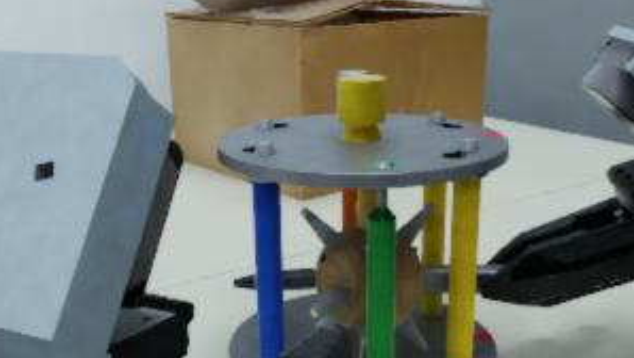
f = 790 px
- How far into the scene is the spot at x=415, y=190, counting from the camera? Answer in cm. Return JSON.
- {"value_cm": 72.8}
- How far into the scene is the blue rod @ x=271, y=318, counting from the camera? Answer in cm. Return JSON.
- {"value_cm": 35.5}
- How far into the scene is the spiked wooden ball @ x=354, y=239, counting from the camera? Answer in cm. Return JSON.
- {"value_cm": 36.4}
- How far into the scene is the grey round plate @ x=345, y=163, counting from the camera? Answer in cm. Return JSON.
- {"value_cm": 32.5}
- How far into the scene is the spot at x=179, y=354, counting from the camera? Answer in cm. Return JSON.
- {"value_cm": 17.7}
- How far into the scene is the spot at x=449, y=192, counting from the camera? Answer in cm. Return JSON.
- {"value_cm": 72.0}
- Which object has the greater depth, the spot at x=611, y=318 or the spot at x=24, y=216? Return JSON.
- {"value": "spot at x=611, y=318"}
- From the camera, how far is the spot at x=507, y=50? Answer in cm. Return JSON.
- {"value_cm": 111.6}
